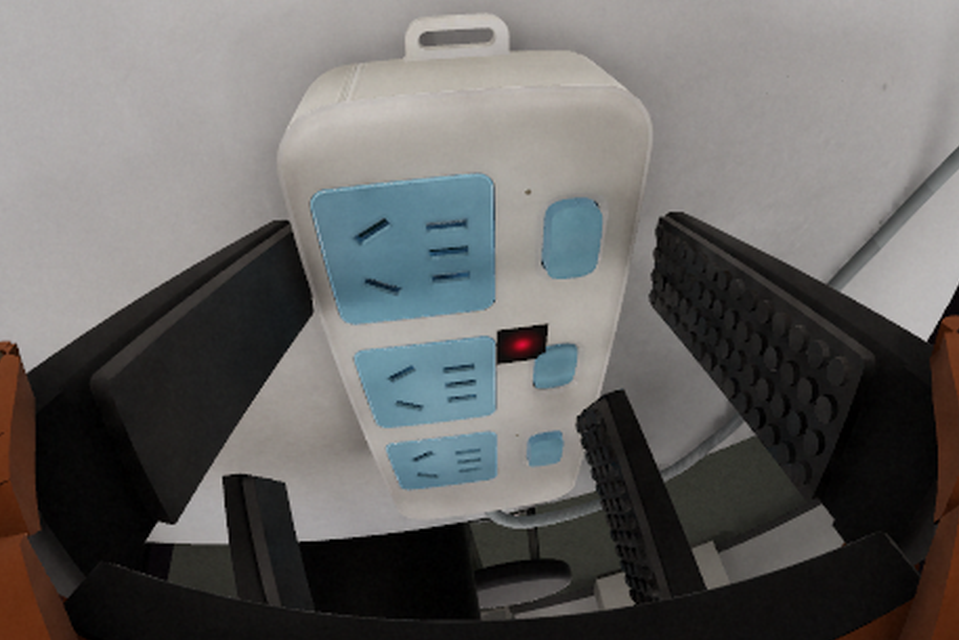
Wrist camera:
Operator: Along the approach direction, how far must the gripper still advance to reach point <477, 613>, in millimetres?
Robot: 100 millimetres
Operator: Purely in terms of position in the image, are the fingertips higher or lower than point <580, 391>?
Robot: higher
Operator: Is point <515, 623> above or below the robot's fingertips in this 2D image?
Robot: below
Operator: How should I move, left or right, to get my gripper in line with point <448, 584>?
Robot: left
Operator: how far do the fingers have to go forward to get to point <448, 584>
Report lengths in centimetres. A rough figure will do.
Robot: 11 centimetres
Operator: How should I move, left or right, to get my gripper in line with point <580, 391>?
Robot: right
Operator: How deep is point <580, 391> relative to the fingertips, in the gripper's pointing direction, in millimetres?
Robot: 6 millimetres
